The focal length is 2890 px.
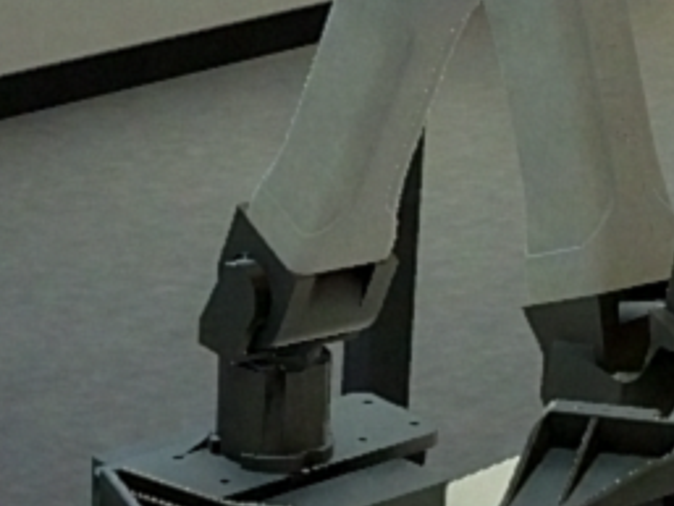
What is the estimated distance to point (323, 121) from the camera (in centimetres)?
146.3

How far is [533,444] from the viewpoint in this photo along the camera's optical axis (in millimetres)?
1176

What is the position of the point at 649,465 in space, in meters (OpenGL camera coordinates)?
(0.125, -0.085, -1.152)

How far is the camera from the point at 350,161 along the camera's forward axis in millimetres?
1455

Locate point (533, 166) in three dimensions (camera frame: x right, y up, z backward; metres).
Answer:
(0.091, 0.040, -1.330)

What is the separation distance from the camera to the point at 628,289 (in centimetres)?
135.5

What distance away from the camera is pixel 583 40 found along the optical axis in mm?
1308

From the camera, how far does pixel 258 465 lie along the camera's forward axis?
5.119 ft

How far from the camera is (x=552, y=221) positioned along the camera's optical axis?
1.321 meters

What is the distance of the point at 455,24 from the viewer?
1421 millimetres

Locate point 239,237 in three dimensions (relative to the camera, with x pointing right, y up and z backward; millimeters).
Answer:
(-51, 8, -1525)

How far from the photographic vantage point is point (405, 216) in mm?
2631
